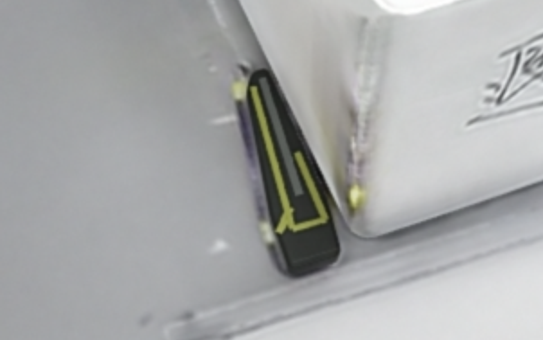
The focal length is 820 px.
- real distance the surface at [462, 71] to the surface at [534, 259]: 6.6 in
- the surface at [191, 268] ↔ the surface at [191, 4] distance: 8.8 in
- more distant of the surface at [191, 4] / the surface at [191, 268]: the surface at [191, 4]
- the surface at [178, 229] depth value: 20.7 in
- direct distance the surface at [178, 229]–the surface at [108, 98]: 4.8 in
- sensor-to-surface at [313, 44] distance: 18.2 in
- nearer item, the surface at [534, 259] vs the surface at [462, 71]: the surface at [462, 71]
